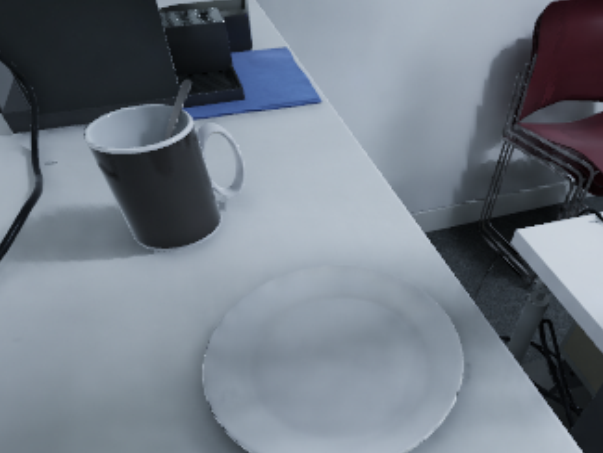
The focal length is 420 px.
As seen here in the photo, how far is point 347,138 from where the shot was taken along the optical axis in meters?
0.619

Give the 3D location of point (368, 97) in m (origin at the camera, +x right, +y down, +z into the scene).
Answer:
(0.260, -0.375, 1.580)

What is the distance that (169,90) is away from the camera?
705 millimetres

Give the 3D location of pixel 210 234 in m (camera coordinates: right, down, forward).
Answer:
(-0.081, 0.023, 0.460)

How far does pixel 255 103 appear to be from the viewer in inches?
28.35

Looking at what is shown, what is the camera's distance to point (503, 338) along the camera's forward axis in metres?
0.967

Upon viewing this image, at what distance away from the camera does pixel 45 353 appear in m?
0.355

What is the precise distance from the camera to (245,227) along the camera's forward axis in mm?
472

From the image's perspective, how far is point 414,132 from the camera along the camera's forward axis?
167.9 centimetres

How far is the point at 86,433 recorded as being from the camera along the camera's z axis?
287 mm

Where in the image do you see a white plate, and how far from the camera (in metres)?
(318,349), 0.318 metres
